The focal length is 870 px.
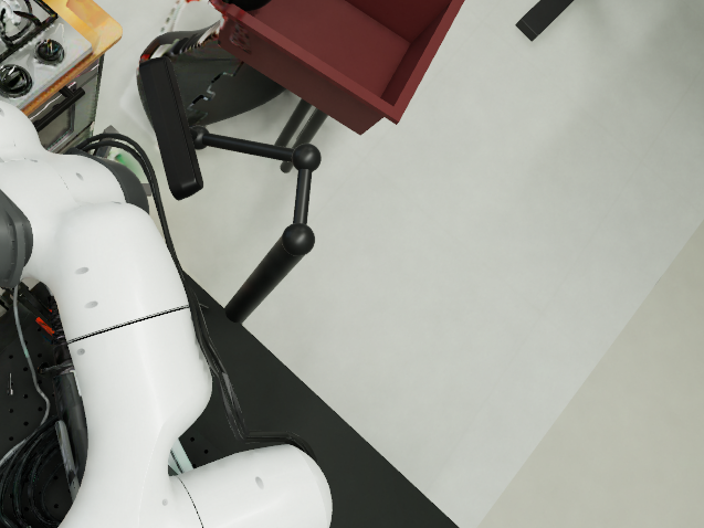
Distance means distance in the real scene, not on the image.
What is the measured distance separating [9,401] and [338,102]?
0.848 metres

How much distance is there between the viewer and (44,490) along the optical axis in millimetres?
1073

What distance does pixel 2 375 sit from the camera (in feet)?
3.618

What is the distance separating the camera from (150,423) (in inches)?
27.50

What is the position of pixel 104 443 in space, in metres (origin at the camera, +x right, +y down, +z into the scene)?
(-0.204, 0.148, 0.704)

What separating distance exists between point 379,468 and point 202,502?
1.858 ft

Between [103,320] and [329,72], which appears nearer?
[103,320]

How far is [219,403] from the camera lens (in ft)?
3.936

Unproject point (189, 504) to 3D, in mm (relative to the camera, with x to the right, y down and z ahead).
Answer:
(-135, 199, 713)

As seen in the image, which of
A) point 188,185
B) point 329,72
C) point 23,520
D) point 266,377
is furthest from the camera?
point 329,72

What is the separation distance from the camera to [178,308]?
2.426 feet

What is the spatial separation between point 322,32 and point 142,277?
1.164m

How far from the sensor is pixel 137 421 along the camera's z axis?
69.8cm

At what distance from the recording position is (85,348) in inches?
27.88

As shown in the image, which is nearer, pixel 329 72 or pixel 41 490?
pixel 41 490

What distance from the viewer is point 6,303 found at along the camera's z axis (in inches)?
47.06

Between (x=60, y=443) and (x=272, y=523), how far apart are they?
17.25 inches

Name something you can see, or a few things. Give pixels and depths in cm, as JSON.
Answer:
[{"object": "red crate", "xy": [355, 72], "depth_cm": 176.5}]
